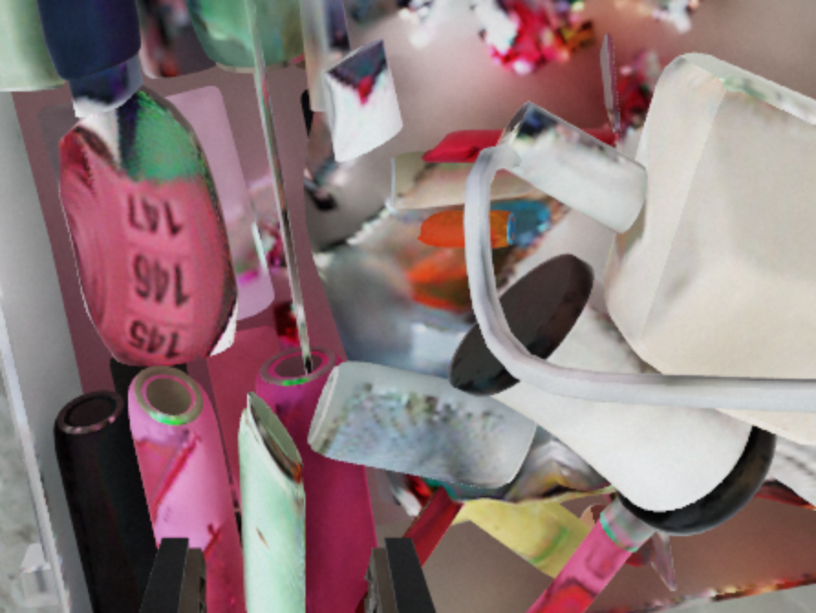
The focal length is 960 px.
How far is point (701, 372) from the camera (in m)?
0.131
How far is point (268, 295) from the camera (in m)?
0.196
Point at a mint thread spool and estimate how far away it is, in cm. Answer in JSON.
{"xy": [277, 612], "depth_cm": 16.4}
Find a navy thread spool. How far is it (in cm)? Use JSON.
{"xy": [83, 15], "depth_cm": 14.4}
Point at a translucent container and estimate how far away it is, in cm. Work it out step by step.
Position in the image: (401, 434)
Edge pixels: (318, 404), (528, 446)
Size in the image = √((528 − 318)² + (446 − 404)²) = 214 px
True size ≈ 3.6 cm
Depth = focal length × true size ÷ size in the image = 960 × 3.6 ÷ 214 = 16.1 cm
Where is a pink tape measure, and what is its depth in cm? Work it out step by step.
Position in the image: (183, 258)
Edge pixels: (118, 108), (178, 363)
Size in the image = √((178 − 118)² + (363 − 108)²) = 262 px
True size ≈ 4.2 cm
Depth = focal length × true size ÷ size in the image = 960 × 4.2 ÷ 262 = 15.4 cm
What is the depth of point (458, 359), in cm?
15.8
